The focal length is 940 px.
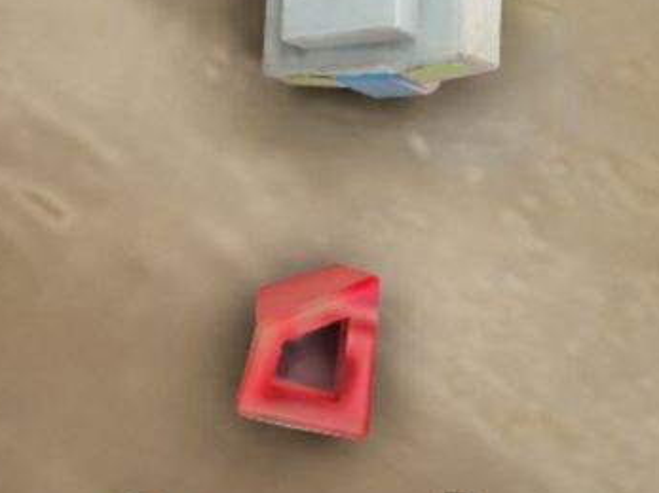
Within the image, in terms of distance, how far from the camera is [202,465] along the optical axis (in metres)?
0.160

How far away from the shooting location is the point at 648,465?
0.162 meters

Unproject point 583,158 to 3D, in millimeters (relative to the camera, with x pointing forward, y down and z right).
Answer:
(162, -15, 44)

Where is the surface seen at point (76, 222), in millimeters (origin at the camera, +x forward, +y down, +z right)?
(160, -4, -43)

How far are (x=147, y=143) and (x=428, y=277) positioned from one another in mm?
53

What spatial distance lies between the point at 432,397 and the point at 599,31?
69 mm

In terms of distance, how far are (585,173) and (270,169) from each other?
0.054m

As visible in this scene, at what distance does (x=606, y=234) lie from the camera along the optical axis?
16.2 centimetres

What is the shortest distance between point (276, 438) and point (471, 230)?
0.049 meters

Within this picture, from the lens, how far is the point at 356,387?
143 millimetres

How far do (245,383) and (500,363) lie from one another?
46 millimetres

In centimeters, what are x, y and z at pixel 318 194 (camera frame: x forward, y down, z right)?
(16.1, -0.9, -0.2)

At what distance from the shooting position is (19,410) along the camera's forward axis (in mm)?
159

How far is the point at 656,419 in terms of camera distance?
0.532ft

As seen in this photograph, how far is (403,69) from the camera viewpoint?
0.461 feet

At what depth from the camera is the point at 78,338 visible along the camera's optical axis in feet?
0.524

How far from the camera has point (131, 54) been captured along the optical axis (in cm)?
16.0
